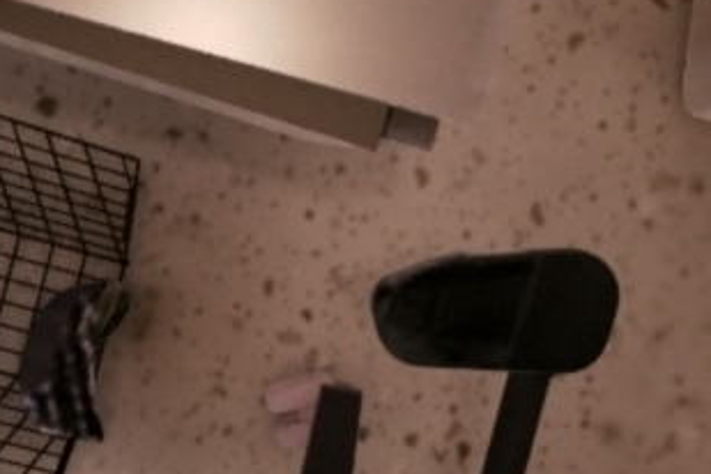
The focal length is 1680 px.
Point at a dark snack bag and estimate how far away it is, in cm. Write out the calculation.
Position in the image: (56, 357)
Edges: (54, 434), (85, 283)
Size in pixels = sqrt((85 - 54)^2 + (434 - 283)^2) = 154 px
Real size: about 12.5 cm
Distance from the camera = focal length * real size / size in pixels = 1680 * 12.5 / 154 = 136.4 cm
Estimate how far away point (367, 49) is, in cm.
53.1
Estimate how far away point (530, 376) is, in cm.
94.7
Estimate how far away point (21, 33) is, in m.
0.554
